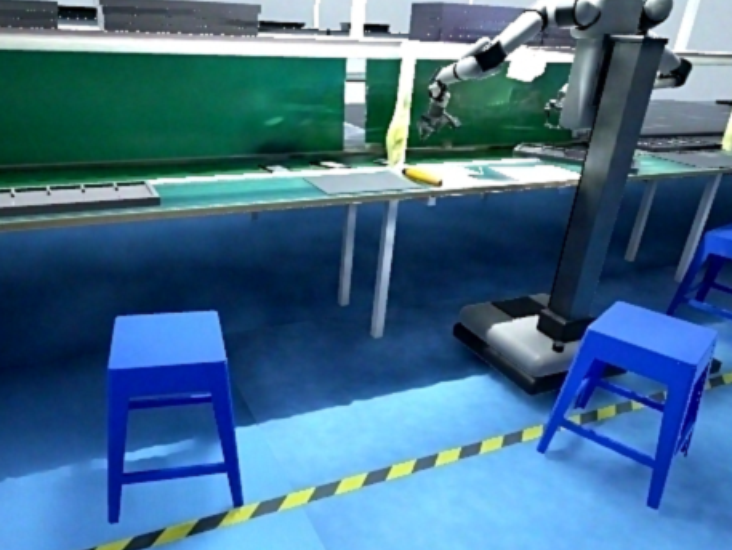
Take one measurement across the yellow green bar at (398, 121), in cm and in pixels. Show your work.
True size ≈ 38.8 cm
Edges: (393, 168), (406, 57)
Apparent size = √((406 − 393)² + (168 − 57)²) = 112 px
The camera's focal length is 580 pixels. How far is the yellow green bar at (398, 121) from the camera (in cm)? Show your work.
Depth = focal length × true size / apparent size = 580 × 38.8 / 112 = 200.9 cm
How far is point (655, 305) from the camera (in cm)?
298.7
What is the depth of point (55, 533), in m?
1.518
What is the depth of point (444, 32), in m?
2.129
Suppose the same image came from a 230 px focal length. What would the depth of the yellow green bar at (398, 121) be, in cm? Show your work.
Depth = focal length × true size / apparent size = 230 × 38.8 / 112 = 79.7 cm
